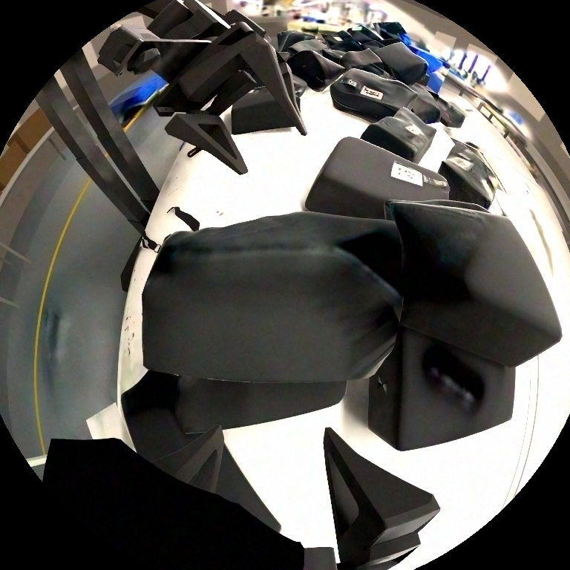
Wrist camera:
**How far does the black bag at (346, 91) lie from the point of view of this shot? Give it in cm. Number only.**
44.7

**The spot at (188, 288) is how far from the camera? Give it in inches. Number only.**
6.8

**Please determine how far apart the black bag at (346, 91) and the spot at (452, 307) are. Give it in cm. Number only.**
68.0

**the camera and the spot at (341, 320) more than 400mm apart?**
No.

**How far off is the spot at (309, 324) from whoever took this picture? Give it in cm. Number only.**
17.6

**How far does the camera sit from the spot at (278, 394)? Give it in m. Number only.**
0.219

